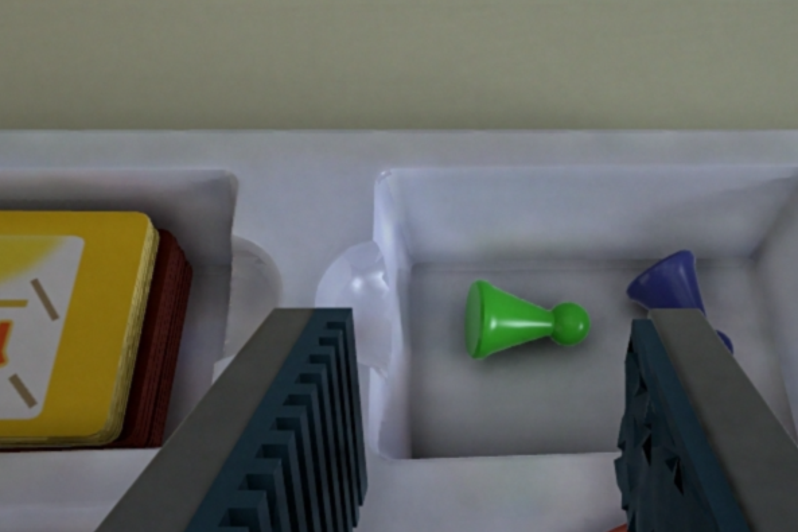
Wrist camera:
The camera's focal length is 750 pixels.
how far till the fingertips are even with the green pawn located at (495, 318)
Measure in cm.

6.4 centimeters forward.

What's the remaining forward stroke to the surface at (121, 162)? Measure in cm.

About 7.4 centimeters.

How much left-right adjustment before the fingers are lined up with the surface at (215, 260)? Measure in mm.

Roughly 63 millimeters to the left for the surface at (215, 260).

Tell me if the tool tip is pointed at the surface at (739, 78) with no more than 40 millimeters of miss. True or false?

False

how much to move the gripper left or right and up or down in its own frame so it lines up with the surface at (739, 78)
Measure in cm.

The sideways and vertical offset from the gripper's axis to the surface at (739, 78) is 6.9 centimeters to the right and 2.2 centimeters up.

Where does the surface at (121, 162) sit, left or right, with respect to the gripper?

Left, as far as I can tell.

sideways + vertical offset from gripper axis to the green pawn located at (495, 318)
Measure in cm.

The alignment correction needed for the green pawn located at (495, 318) in the gripper frame is 0.1 centimeters to the right and 1.6 centimeters down.

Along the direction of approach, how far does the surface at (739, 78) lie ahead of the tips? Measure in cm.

About 14.6 centimeters, forward only.

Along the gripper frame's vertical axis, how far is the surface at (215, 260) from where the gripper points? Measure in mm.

The TCP, moving up or down in the end effector's frame to center on the surface at (215, 260), needs to go 11 millimeters down.

